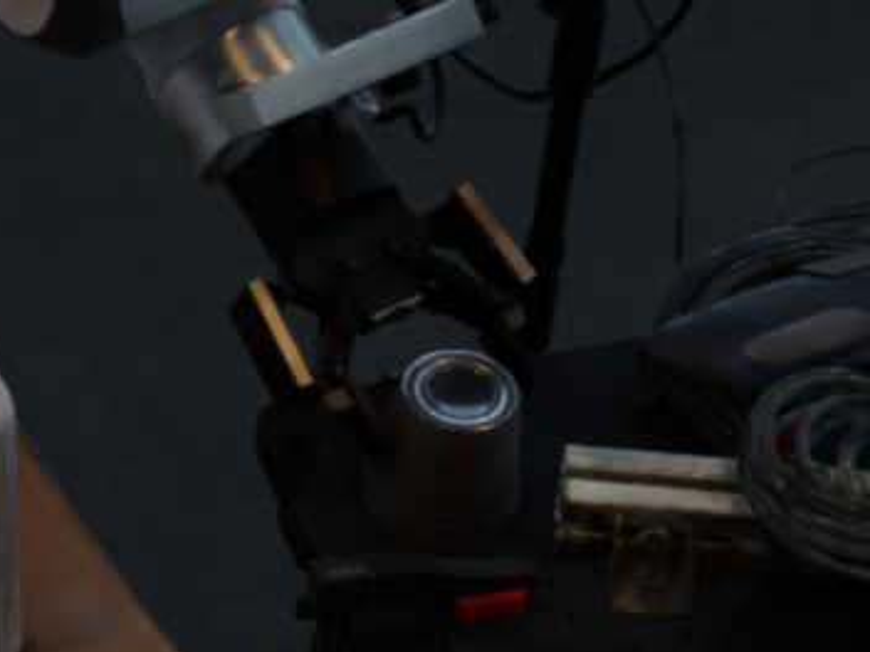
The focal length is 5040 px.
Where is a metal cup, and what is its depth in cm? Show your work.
Location: (456, 477)
Opposite edges: (438, 545), (444, 351)
Apparent span = sqrt((444 - 438)**2 + (545 - 351)**2) = 194 px
True span ~ 9.5 cm
Depth = focal length * true span / apparent span = 5040 * 9.5 / 194 = 246.8 cm
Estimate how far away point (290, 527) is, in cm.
248.0
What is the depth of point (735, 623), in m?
2.42
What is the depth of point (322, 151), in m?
2.46
